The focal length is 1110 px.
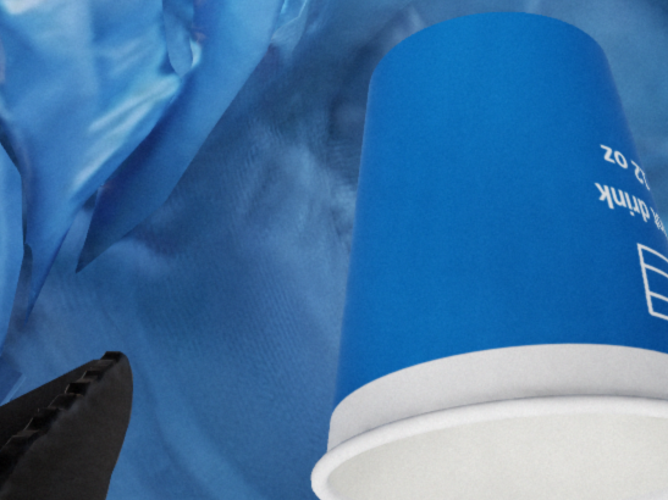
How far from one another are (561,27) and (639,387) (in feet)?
0.29

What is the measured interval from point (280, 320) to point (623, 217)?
15.8 centimetres

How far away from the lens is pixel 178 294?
11.60 inches

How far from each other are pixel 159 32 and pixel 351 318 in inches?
2.88

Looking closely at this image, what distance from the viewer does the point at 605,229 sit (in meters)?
0.21

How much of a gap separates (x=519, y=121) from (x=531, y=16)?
31 millimetres

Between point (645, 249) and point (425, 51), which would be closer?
point (645, 249)

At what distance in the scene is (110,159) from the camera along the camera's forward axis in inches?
9.43

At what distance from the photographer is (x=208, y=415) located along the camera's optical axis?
0.28 meters

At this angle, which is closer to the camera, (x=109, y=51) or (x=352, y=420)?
(x=352, y=420)

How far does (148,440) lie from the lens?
25.9 centimetres

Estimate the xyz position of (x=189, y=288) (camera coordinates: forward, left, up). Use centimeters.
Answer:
(30.2, 3.8, -1.0)

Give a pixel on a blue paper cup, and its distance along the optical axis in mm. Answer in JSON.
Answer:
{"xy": [509, 321], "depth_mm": 197}

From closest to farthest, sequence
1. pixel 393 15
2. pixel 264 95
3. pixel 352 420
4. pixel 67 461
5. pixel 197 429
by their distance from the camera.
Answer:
pixel 67 461
pixel 352 420
pixel 197 429
pixel 264 95
pixel 393 15

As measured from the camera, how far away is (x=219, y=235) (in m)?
0.33

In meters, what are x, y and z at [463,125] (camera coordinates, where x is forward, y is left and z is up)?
(0.224, -0.026, 0.025)

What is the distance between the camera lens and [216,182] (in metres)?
0.33

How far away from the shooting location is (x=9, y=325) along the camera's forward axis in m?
0.23
